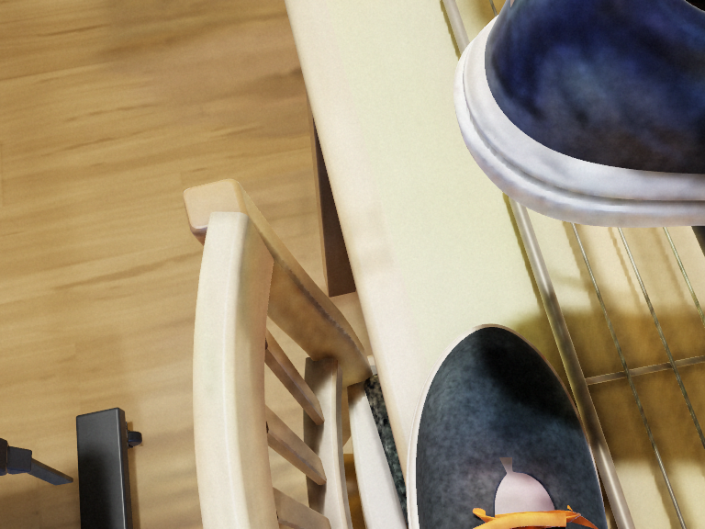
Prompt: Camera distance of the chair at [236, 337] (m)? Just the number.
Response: 0.409

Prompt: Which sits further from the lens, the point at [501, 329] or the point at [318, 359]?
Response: point at [318, 359]

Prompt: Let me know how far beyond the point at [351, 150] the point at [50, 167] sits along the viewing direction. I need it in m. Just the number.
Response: 0.884

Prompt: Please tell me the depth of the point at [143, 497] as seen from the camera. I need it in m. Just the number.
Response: 1.206

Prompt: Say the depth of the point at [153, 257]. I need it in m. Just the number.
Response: 1.383

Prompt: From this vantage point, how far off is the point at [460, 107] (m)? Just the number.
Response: 0.281

